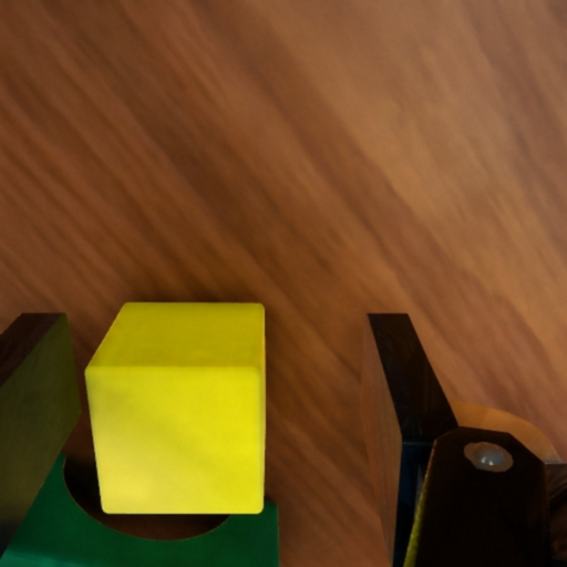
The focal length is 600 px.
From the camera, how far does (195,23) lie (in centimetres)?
10.6

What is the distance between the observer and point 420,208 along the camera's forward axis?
0.12 meters

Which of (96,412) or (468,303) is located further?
(468,303)

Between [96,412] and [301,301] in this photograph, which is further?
[301,301]

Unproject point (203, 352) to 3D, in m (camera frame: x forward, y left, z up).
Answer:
(0.101, 0.014, -0.012)

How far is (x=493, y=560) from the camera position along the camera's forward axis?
0.163 ft

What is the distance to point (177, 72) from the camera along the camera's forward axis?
0.358 feet

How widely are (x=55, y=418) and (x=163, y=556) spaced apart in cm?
3.8

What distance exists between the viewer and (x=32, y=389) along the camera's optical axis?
9.0 cm

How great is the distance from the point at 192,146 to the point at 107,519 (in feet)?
0.30

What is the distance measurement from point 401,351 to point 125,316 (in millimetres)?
54

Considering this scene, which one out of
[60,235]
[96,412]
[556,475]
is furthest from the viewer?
[60,235]

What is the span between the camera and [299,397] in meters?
0.13

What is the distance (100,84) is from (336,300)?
0.06m

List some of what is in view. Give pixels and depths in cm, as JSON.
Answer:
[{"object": "yellow cube building block", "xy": [196, 369], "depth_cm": 9.6}]

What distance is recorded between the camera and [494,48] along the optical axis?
0.11 metres

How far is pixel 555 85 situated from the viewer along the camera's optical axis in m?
0.11

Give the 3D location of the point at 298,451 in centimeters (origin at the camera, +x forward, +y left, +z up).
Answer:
(13.7, -0.3, -3.8)
